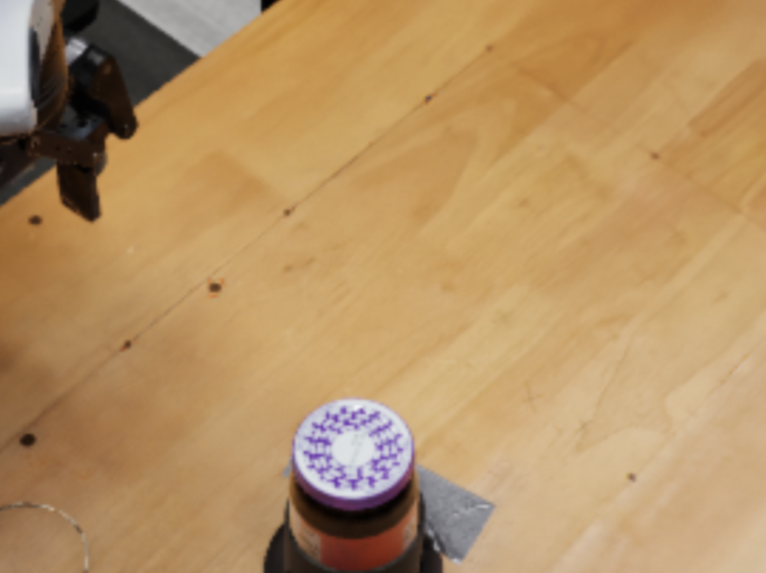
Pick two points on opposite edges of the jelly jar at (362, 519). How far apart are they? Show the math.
True span: about 6.9 cm
Opposite edges: (289, 521), (416, 518)
Apparent span = sqrt((416 - 289)^2 + (521 - 518)^2) = 127 px
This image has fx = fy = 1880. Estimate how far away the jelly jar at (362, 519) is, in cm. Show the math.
Depth = focal length * true span / apparent span = 1880 * 6.9 / 127 = 102.1 cm
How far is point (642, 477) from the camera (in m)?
1.173
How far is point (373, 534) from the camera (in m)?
1.015
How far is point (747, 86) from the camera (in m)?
1.377
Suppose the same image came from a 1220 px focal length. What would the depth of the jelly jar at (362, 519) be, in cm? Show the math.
Depth = focal length * true span / apparent span = 1220 * 6.9 / 127 = 66.3 cm
